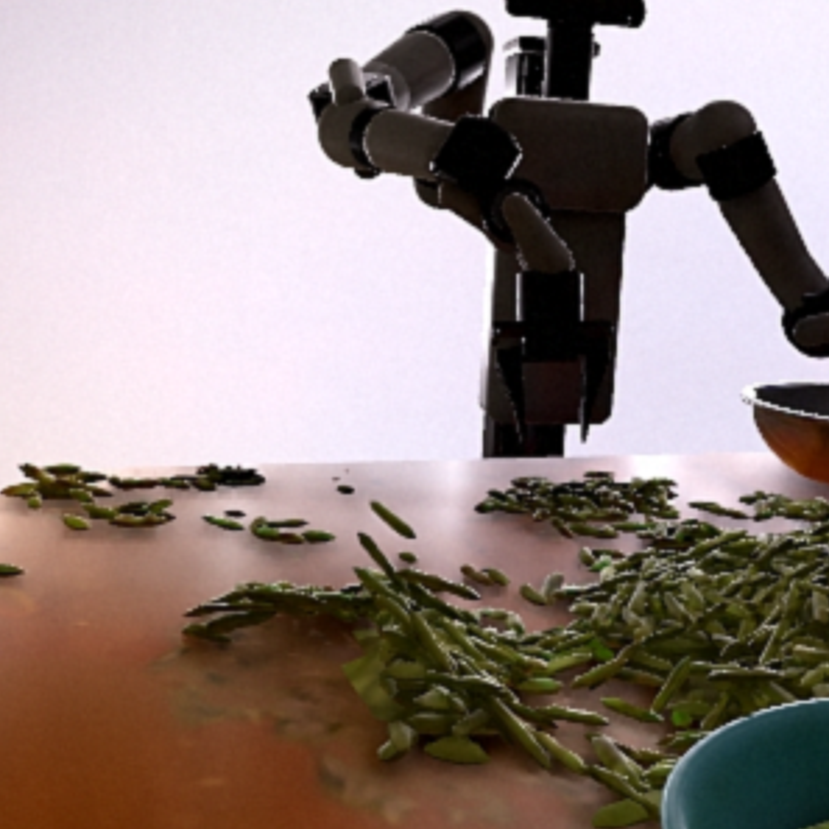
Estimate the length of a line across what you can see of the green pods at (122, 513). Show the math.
True size ≈ 5.7 cm
Edges: (86, 513), (167, 513)
Size in pixels = 167 − 86 = 81 px
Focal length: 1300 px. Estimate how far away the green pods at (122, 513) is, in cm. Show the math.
Depth = focal length × true size ÷ size in pixels = 1300 × 5.7 ÷ 81 = 91.5 cm
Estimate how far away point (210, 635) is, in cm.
74.4
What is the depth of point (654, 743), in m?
0.656
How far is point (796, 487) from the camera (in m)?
1.246
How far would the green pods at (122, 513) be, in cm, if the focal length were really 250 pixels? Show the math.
Depth = focal length × true size ÷ size in pixels = 250 × 5.7 ÷ 81 = 17.6 cm
